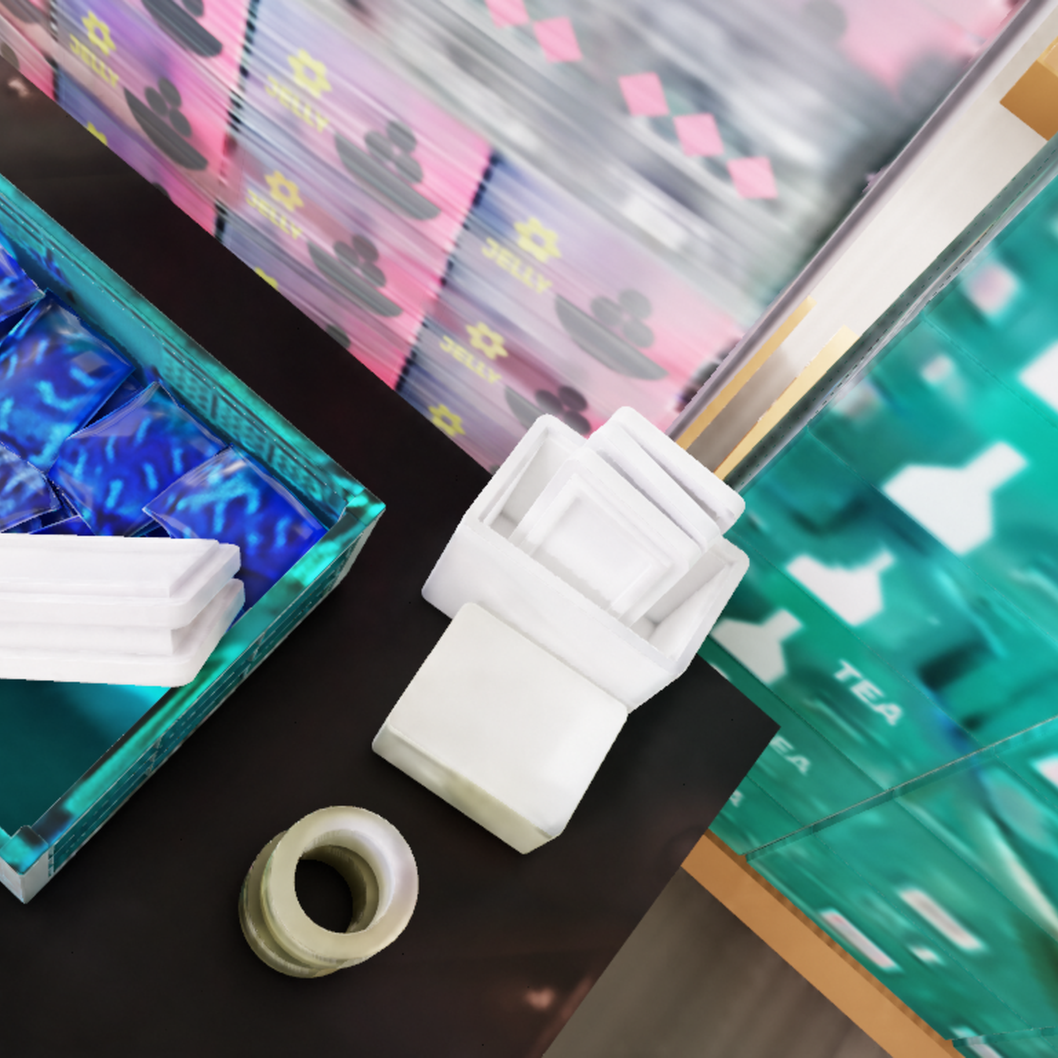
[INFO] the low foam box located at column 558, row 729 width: 170 millimeters
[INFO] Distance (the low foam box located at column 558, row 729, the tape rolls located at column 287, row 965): 293 millimeters
